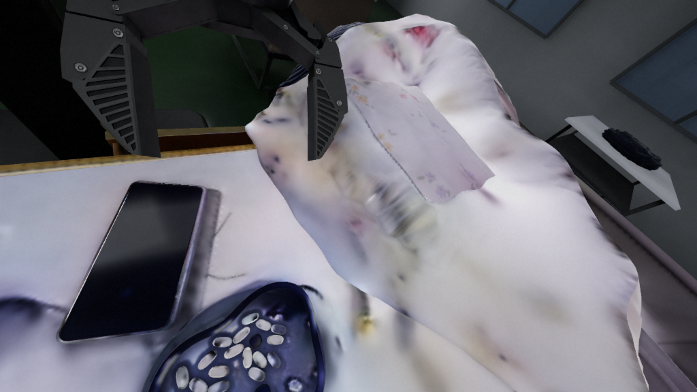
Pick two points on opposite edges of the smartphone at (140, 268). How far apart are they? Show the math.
Actual size ~ 8.9 cm
Opposite edges: (98, 248), (185, 291)
Size in pixels = sqrt((185 - 98)**2 + (291 - 248)**2) = 97 px
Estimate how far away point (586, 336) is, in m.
0.285
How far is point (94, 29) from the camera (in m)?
0.115
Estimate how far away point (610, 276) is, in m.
0.285
